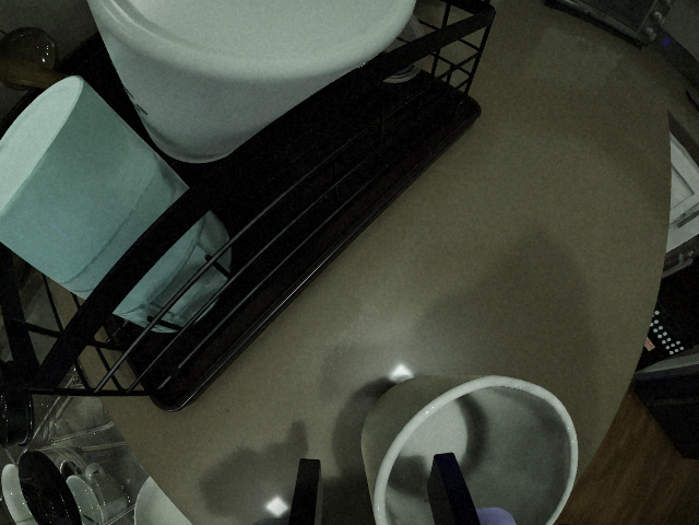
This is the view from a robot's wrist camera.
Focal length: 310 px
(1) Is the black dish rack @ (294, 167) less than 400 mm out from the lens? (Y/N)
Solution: Y
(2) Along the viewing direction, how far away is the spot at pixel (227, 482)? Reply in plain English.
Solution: From the viewpoint of this photo, the spot at pixel (227, 482) is 151 mm away.
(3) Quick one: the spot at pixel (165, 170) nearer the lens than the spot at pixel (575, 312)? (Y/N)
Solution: Y
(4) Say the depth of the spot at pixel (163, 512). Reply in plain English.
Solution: From the lens, the spot at pixel (163, 512) is about 225 mm away.
